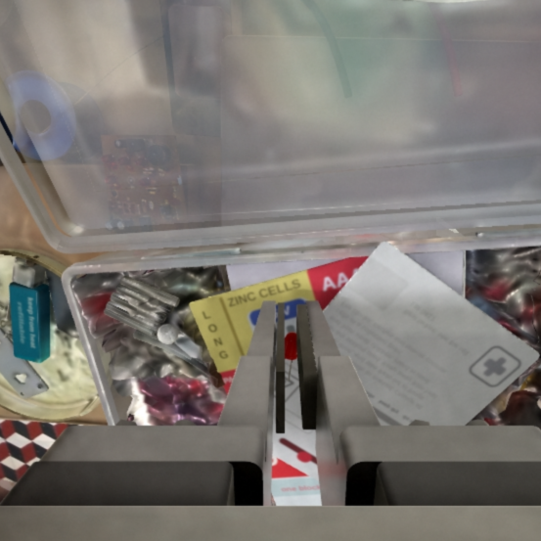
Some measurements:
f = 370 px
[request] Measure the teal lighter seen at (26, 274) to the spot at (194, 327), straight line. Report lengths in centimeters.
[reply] roughly 17.5 cm
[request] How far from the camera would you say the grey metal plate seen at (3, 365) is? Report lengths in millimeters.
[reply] roughly 315 mm
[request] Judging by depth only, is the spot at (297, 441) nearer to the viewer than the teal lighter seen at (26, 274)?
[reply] yes
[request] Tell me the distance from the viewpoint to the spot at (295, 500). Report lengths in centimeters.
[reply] roughly 19.2 cm
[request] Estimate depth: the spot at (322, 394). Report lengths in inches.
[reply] roughly 2.8 in
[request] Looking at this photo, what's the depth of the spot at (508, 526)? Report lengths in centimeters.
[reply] roughly 3.2 cm
